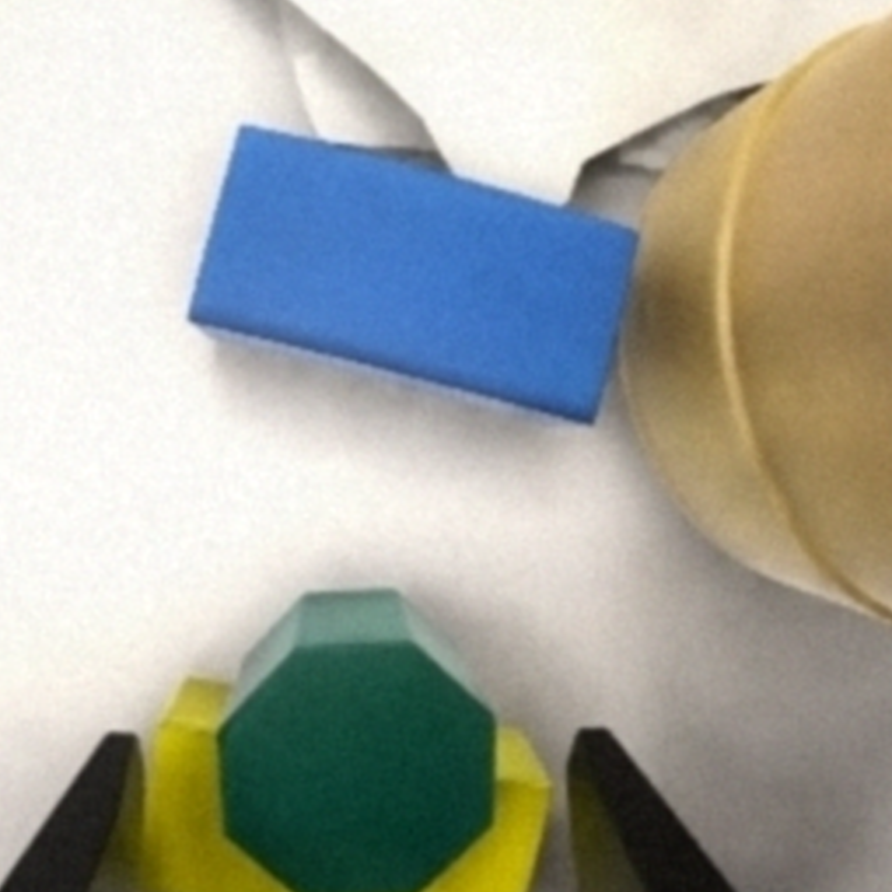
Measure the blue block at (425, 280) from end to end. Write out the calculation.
Actual size ≈ 6.0 cm
Opposite edges: (210, 225), (618, 330)
Size in the image = sqrt((618 - 210)^2 + (330 - 225)^2) = 421 px
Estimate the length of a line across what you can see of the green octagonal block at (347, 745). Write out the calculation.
Actual size ≈ 3.8 cm
Opposite edges: (216, 745), (495, 745)
Size in the image = 495 - 216 = 279 px
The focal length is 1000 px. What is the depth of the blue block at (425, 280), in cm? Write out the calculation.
Distance = focal length * actual size / size in the image = 1000 * 6.0 / 421 = 14.3 cm
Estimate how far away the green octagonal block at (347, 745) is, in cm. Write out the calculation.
Distance = focal length * actual size / size in the image = 1000 * 3.8 / 279 = 13.6 cm
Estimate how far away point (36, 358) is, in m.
0.168
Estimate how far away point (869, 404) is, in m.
0.089
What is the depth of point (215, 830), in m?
0.146
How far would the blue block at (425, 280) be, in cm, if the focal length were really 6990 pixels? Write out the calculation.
Distance = focal length * actual size / size in the image = 6990 * 6.0 / 421 = 99.6 cm
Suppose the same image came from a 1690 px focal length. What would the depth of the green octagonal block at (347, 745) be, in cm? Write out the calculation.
Distance = focal length * actual size / size in the image = 1690 * 3.8 / 279 = 23.0 cm
